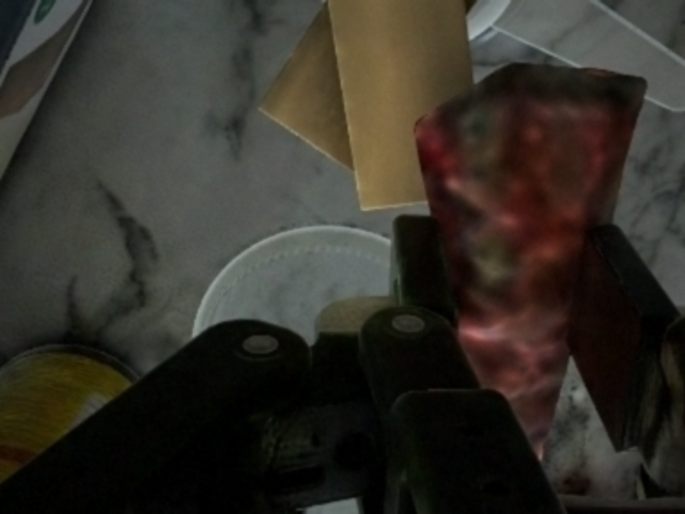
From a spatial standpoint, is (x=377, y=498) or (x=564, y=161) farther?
(x=564, y=161)

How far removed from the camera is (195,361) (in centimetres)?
11.4

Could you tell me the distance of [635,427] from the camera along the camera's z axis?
0.140 meters

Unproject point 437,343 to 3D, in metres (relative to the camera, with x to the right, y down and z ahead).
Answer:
(0.011, 0.010, 0.120)

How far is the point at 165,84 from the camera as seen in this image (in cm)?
39.6

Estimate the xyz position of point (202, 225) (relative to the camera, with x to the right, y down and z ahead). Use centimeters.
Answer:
(-5.8, -1.3, 41.6)

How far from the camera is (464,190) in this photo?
15.7 centimetres

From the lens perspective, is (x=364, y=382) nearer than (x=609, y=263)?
Yes

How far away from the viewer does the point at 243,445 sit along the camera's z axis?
11.9 centimetres

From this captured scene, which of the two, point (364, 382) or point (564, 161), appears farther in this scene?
point (564, 161)

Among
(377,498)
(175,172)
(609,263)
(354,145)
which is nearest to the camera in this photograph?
(377,498)

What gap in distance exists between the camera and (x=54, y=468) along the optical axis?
0.095m

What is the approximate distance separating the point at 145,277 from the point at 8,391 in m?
0.071

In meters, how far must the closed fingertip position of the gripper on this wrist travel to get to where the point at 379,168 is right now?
0.036

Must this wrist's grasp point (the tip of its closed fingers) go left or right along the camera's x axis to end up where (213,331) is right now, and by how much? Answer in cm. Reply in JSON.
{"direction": "left", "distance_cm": 4.2}

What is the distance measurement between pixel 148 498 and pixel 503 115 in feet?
0.277

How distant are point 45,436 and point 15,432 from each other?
0.011 metres

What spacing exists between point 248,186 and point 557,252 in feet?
0.848

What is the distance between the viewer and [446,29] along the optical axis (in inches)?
7.22

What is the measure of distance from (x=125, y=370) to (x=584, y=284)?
30.5 centimetres

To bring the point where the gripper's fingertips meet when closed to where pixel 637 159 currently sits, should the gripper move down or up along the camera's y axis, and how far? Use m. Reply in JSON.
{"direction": "up", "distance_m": 0.041}

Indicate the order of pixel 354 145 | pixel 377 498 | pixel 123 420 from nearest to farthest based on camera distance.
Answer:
pixel 123 420 < pixel 377 498 < pixel 354 145

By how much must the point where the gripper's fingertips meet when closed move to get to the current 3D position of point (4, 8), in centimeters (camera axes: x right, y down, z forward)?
(-12.1, -7.2, 11.1)

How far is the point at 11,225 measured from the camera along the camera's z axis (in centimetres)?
42.2

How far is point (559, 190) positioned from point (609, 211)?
13 millimetres

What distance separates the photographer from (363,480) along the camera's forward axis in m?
0.126

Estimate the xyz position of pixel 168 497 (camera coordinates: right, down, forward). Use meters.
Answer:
(-0.017, 0.024, 0.100)
